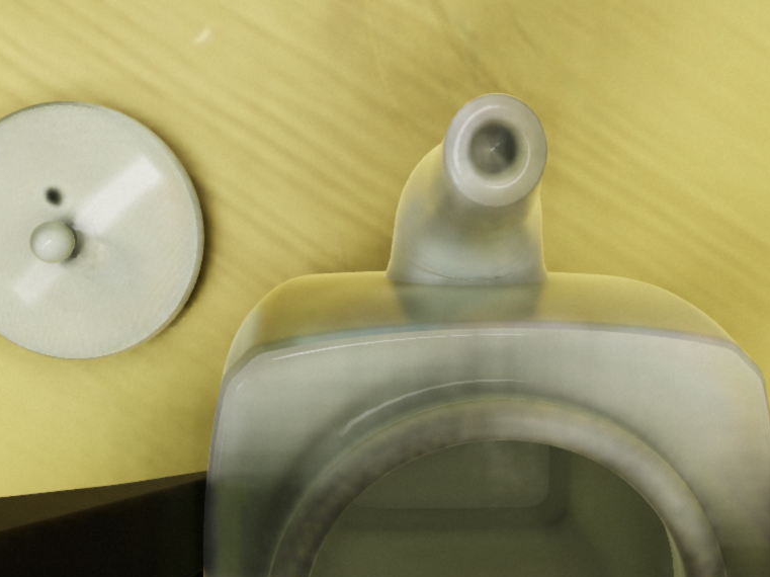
jaw tip to the gray teapot lid located at (110, 221) distance - 3.8 in
